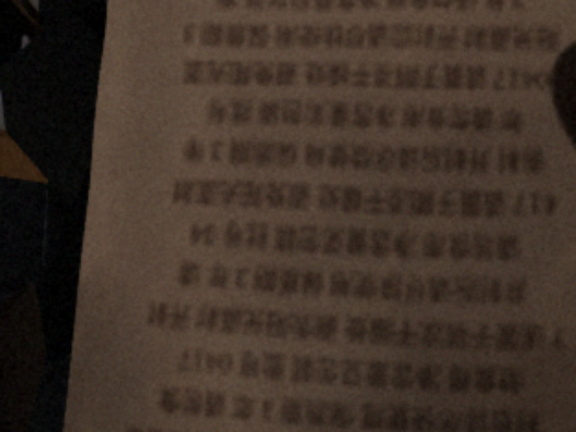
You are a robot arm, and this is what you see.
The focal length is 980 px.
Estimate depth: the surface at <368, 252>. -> Maybe 11.8 cm.
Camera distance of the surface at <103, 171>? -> Its depth is about 13.1 cm.
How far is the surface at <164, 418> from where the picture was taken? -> It's roughly 12.1 cm from the lens.
